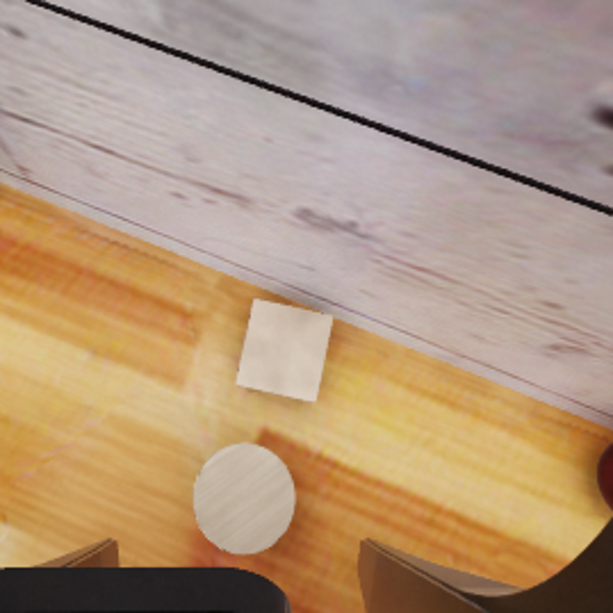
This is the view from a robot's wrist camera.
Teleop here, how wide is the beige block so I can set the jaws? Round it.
0.03 meters

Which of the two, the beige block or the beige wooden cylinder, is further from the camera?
the beige block

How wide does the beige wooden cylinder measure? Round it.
0.03 meters

